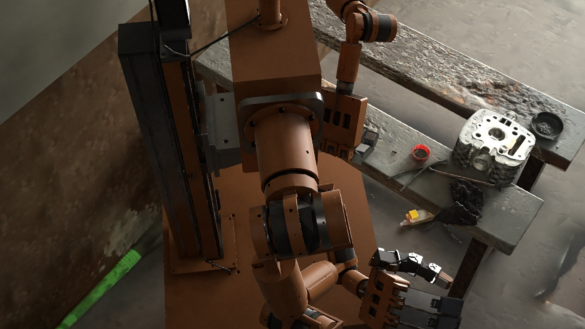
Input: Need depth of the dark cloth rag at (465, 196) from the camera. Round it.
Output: 176 centimetres
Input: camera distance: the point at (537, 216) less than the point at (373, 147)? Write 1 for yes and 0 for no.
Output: 0
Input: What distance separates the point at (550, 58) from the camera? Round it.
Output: 287 centimetres
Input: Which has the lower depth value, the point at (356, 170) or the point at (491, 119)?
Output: the point at (491, 119)
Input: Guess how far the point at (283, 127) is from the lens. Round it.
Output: 124 centimetres
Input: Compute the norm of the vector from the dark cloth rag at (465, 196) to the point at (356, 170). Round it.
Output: 49 centimetres
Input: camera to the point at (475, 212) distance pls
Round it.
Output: 175 centimetres
